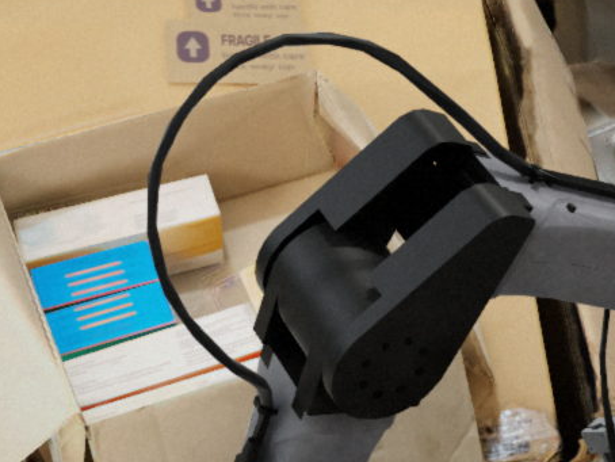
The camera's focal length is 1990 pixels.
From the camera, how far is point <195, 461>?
The estimated depth of point <195, 461> from the camera is 1.26 meters.

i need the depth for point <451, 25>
In this image, the depth of point <451, 25> is roughly 1.61 meters.

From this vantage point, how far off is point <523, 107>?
From the viewpoint of this photo, point <523, 107> is 1.64 meters away.

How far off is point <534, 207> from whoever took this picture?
Along the camera's viewing axis, point <534, 207> is 0.93 meters out.

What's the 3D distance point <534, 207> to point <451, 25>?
The real-world distance between point <534, 207> and point <451, 25> is approximately 0.70 meters.

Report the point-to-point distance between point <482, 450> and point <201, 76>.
The vector from point <482, 450> to point <201, 76> has a length of 0.41 meters.

